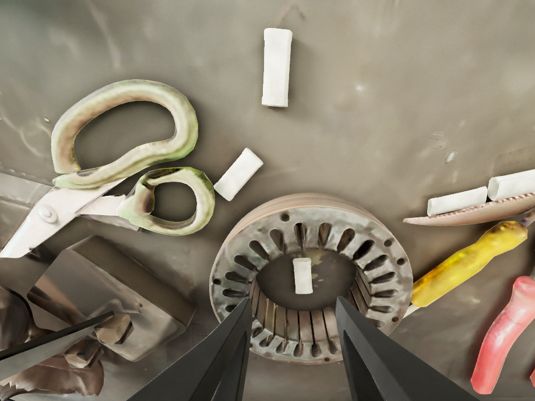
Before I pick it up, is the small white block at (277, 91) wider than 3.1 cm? No.
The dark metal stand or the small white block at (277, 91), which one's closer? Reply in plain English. Measured from the camera, the closer of the small white block at (277, 91) and the dark metal stand is the small white block.
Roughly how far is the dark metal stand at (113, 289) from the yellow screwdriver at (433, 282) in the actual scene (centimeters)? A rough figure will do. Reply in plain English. The actual distance between the dark metal stand at (113, 289) and the yellow screwdriver at (433, 282) is close to 22 cm.
